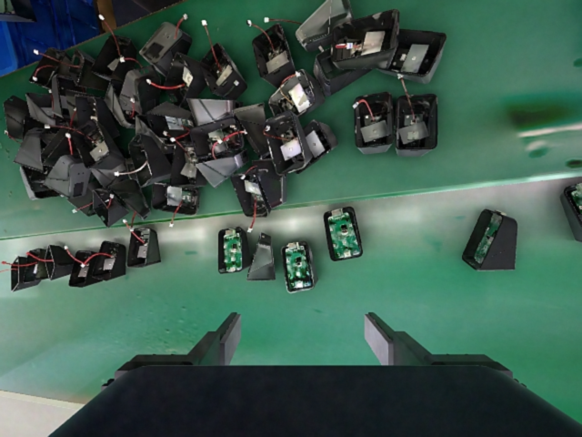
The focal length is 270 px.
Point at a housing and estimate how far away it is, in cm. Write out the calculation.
Location: (268, 48)
Opposite edges: (254, 56), (288, 47)
Apparent size = √((288 − 254)² + (56 − 47)²) = 35 px
True size ≈ 4.5 cm
Depth = focal length × true size / apparent size = 270 × 4.5 / 35 = 34.7 cm
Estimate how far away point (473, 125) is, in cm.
29.8
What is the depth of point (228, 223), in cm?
42.0
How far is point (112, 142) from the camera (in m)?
0.39
